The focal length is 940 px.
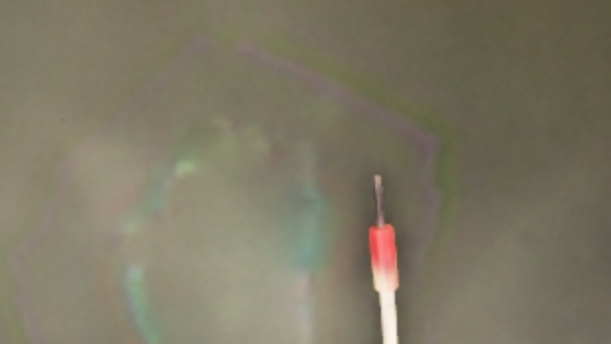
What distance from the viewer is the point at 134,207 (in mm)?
155

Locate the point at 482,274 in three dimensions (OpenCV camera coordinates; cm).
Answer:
(3.0, 1.7, 15.5)

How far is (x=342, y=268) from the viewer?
0.16m

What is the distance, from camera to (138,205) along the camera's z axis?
15.4 cm

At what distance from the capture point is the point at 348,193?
15.2 centimetres

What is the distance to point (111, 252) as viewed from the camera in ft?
0.52

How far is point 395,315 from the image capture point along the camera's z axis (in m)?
0.15

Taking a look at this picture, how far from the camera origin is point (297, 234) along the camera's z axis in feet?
0.51

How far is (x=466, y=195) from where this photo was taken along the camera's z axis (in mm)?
151
